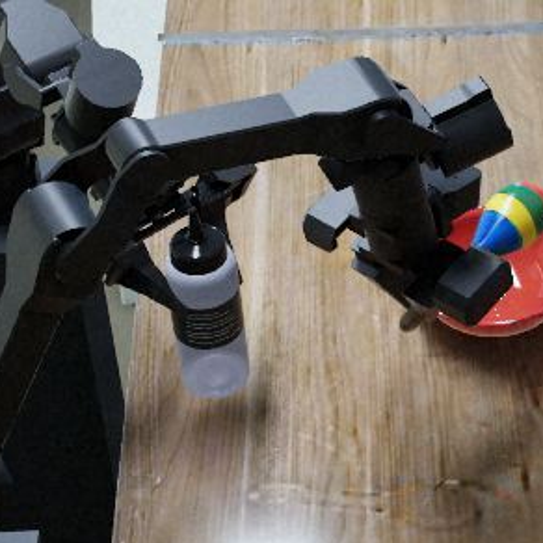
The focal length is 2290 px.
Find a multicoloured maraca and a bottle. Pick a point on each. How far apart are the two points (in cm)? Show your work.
Multicoloured maraca: pixel (503, 231), depth ≈ 198.0 cm
Bottle: pixel (207, 357), depth ≈ 196.9 cm
Offset across the image ≈ 27.7 cm
Depth offset = 198.0 - 196.9 = 1.1 cm
Distance = √(offset across the image² + depth offset²) = √(27.7² + 1.1²) = 27.7 cm
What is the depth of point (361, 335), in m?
2.11
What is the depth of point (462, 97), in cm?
179.9
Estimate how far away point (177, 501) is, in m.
1.97
